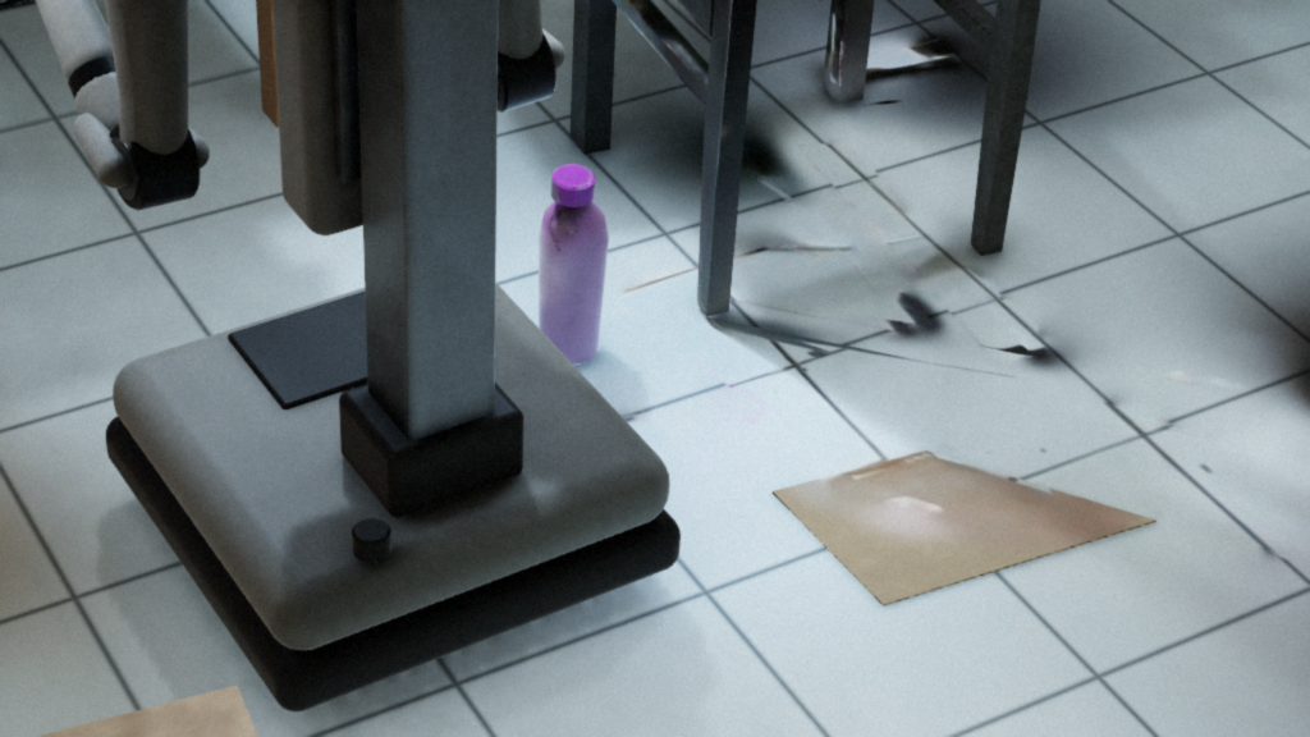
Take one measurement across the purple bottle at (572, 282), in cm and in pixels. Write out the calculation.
Real size ≈ 8.1 cm
Opposite edges: (538, 282), (605, 282)
Apparent size = 605 - 538 = 67 px
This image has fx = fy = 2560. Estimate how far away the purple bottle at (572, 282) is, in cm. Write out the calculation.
Distance from the camera = focal length · real size / apparent size = 2560 · 8.1 / 67 = 309.5 cm
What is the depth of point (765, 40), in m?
3.86
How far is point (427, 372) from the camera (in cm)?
259.1
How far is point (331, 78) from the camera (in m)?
2.49
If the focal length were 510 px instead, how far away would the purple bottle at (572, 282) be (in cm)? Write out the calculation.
Distance from the camera = focal length · real size / apparent size = 510 · 8.1 / 67 = 61.7 cm
